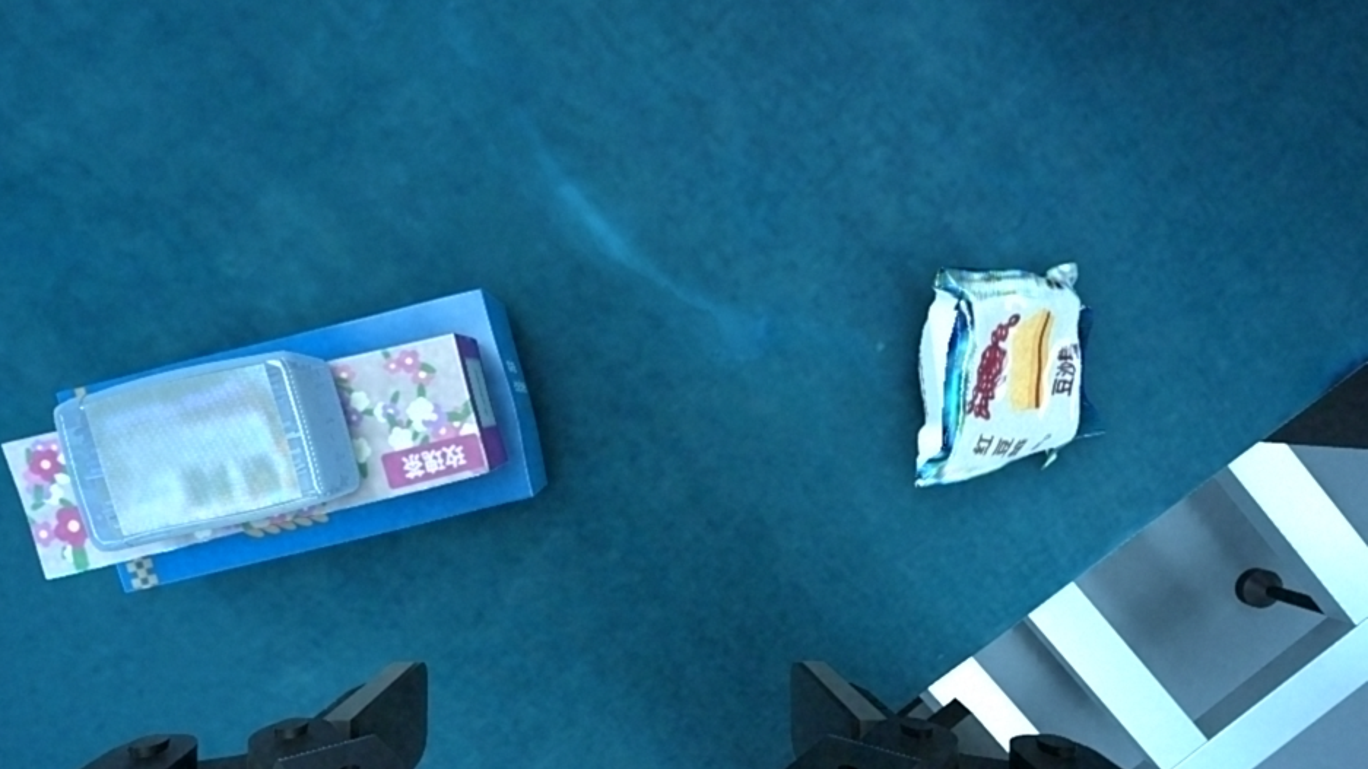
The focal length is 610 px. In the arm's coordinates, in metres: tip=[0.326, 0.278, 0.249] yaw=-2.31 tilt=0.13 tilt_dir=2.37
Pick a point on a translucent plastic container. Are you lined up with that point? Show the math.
Translucent plastic container: at (232, 434)
Where the gripper would land: (617, 530)
Offset right in the image ≈ -0.132 m
Offset up in the image ≈ 0.059 m
Image right, in the arm's axes = (cos(yaw), sin(yaw)) = (cos(-2.31), sin(-2.31)) = (-0.674, -0.739)
Image up, in the arm's axes = (-sin(yaw), cos(yaw)) = (0.739, -0.674)
Move = offset right × image right + offset up × image up = -0.132 × (-0.674, -0.739) + 0.059 × (0.739, -0.674) = (0.133, 0.058) m
Goal = tip + move = (0.326, 0.278) + (0.133, 0.058) = (0.459, 0.336) m
Distance to move = √(0.133² + 0.058²) = 0.145 m
Lined up (within 0.02 m)? 0.145 ≥ 0.02, so no
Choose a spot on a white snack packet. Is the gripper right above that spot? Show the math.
White snack packet: at (1019, 343)
Where the gripper would land: (617, 530)
Offset right in the image ≈ 0.191 m
Offset up in the image ≈ 0.099 m
Image right, in the arm's axes = (cos(yaw), sin(yaw)) = (cos(-2.31), sin(-2.31)) = (-0.674, -0.739)
Image up, in the arm's axes = (-sin(yaw), cos(yaw)) = (0.739, -0.674)
Move = offset right × image right + offset up × image up = 0.191 × (-0.674, -0.739) + 0.099 × (0.739, -0.674) = (-0.056, -0.208) m
Goal = tip + move = (0.326, 0.278) + (-0.056, -0.208) = (0.270, 0.070) m
Distance to move = √((-0.056)² + (-0.208)²) = 0.215 m
Lined up (within 0.02 m)? 0.215 ≥ 0.02, so no
